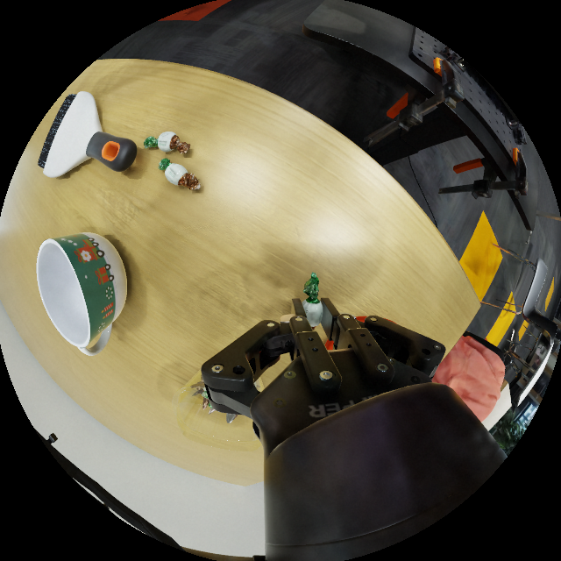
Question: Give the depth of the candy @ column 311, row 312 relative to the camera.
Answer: 15.8 centimetres.

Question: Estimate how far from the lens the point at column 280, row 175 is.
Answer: 17.2 centimetres.

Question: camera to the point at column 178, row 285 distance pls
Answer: 20.2 centimetres.

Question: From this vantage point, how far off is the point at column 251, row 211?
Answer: 18.2 centimetres.

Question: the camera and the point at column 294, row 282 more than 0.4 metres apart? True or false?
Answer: False.

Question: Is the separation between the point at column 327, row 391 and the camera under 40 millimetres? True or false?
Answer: False.

